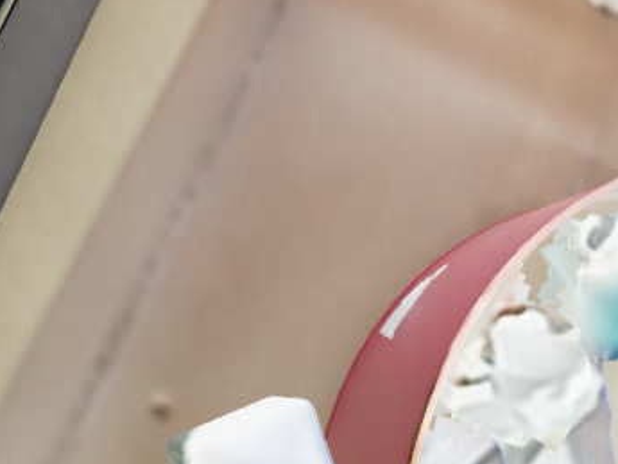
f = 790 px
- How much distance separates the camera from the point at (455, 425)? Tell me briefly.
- Looks like 0.290 m.
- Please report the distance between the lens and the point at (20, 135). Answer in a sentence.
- Its depth is about 0.247 m.
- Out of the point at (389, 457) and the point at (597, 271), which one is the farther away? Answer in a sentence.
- The point at (597, 271), it's more distant.
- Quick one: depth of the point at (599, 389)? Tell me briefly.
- Depth: 0.309 m.
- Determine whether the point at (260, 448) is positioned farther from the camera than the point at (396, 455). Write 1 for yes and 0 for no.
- 0
